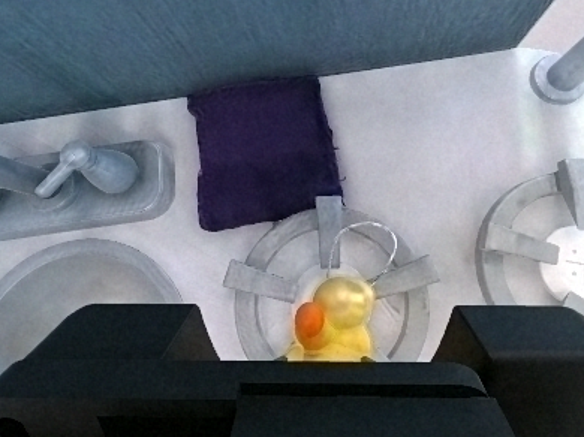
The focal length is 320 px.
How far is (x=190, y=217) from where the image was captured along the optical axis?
244 mm

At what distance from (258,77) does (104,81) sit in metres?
0.110

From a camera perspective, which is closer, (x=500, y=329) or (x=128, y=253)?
(x=500, y=329)

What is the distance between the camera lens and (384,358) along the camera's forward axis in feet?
0.624

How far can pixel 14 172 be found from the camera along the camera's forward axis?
8.00 inches

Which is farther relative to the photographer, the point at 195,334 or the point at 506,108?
the point at 506,108

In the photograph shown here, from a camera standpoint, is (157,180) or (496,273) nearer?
(496,273)

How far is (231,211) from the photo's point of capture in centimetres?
23.3

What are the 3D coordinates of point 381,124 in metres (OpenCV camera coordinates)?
(0.071, -0.074, 0.237)

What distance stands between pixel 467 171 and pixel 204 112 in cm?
20.5

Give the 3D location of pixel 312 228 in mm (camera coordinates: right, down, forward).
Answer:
(16, 6, 222)

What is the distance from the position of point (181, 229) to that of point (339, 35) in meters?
0.178

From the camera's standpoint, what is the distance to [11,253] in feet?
0.841

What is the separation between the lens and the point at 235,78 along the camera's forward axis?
9.72 inches

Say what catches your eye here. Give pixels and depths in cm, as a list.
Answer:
- yellow toy (312, 329): 13.5 cm
- purple cloth (259, 121): 24.0 cm
- tap handle (105, 165): 21.1 cm

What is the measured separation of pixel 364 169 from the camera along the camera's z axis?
0.766 ft

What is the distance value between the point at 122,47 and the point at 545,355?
25.2 cm

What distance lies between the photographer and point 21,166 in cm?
20.9
